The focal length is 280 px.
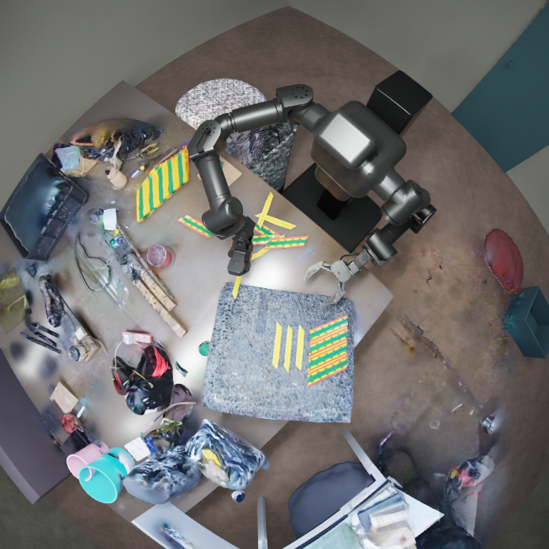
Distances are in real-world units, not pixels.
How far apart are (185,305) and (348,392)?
0.77 meters

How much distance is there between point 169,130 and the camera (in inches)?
50.32

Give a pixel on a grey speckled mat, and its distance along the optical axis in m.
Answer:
(239, 336), 1.070 m

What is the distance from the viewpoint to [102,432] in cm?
104.7

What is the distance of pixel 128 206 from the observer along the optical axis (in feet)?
3.97

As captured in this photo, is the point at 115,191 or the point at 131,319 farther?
the point at 115,191

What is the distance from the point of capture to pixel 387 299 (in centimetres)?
120.8

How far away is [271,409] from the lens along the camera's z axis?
37.41 inches

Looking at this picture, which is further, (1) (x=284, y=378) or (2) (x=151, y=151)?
(2) (x=151, y=151)

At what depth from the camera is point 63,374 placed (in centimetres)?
107.4

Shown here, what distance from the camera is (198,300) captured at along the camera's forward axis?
116.7 cm

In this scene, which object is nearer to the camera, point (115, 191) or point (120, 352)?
point (120, 352)

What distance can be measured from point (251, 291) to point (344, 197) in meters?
0.54

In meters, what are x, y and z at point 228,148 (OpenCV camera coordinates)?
(-0.242, -0.663, 1.346)

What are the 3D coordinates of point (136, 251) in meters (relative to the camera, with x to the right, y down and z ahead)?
(-0.637, -0.107, 1.170)

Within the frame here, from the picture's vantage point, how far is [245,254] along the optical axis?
90.3cm

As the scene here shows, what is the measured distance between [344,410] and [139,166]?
58.12 inches

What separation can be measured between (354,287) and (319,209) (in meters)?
0.66
